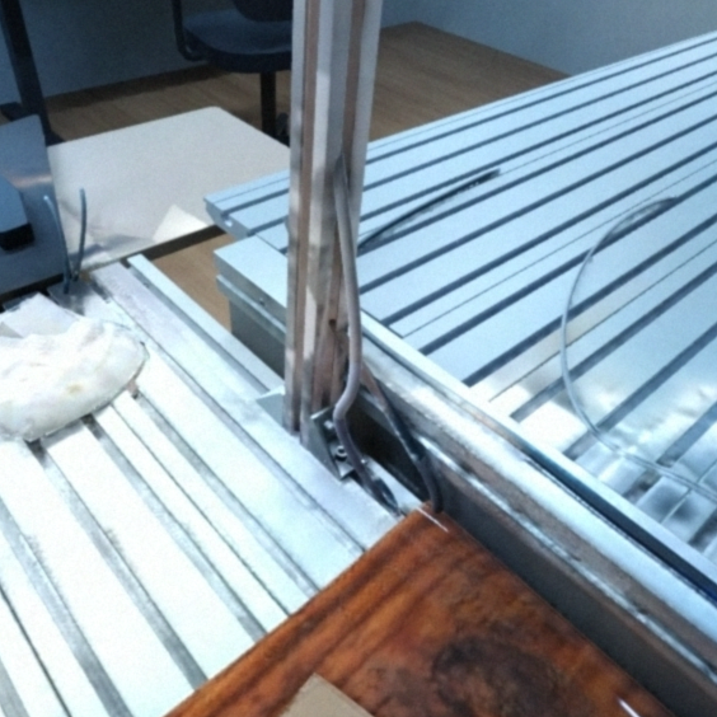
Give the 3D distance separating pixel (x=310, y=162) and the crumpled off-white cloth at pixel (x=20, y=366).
28.7 centimeters
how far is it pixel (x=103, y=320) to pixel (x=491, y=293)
32.4 centimeters
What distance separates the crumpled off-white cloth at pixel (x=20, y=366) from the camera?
49.0 centimeters
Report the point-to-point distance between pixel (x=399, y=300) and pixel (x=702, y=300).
24.2 centimeters
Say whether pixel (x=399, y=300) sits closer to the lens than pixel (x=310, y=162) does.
nope
